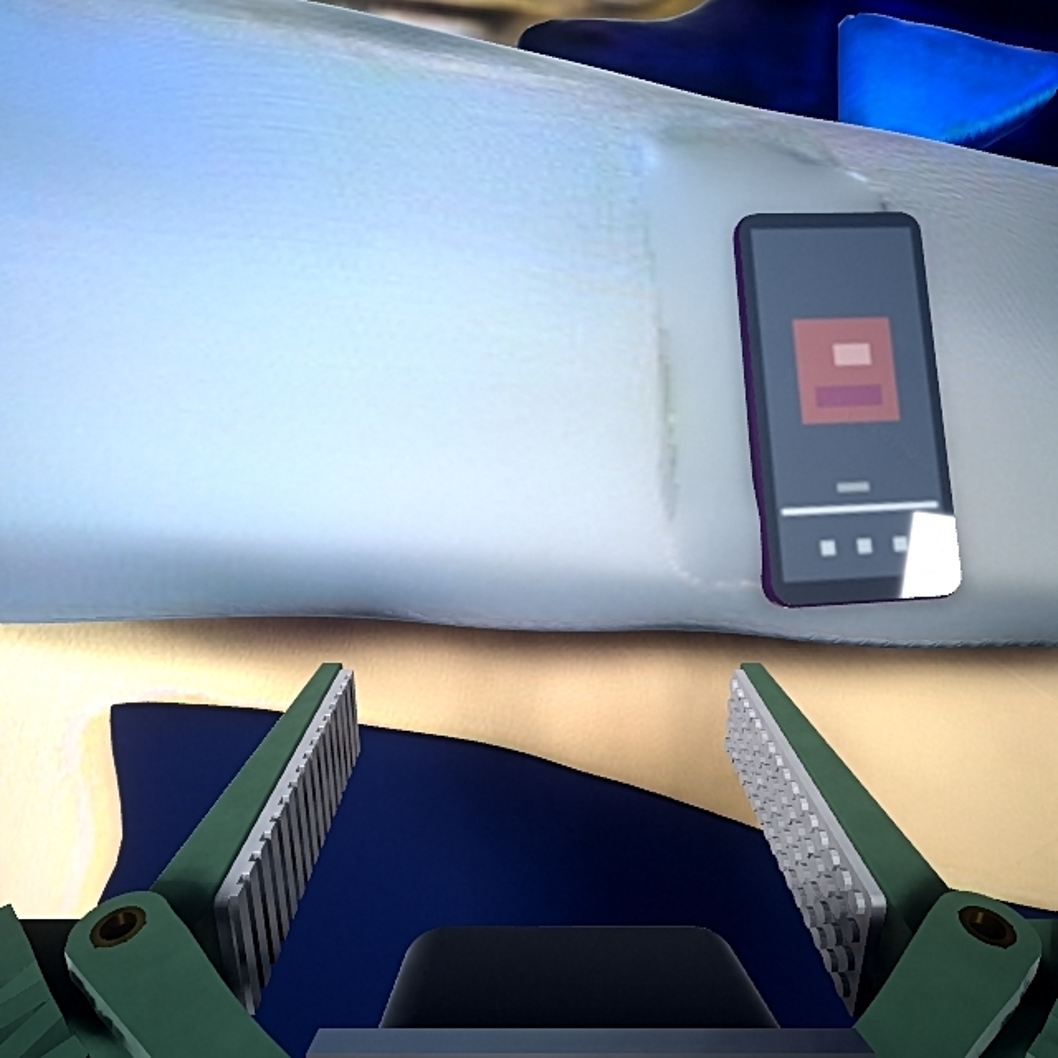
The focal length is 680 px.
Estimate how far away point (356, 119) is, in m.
0.27
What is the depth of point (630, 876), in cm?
37.2
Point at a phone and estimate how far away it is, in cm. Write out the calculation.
Location: (829, 518)
Edges: (829, 213), (863, 603)
Span in pixels = √((863 - 829)² + (603 - 213)²) = 391 px
Actual span ≈ 14.9 cm
Distance = focal length × actual span / span in pixels = 680 × 14.9 / 391 = 25.9 cm
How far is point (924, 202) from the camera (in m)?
0.27
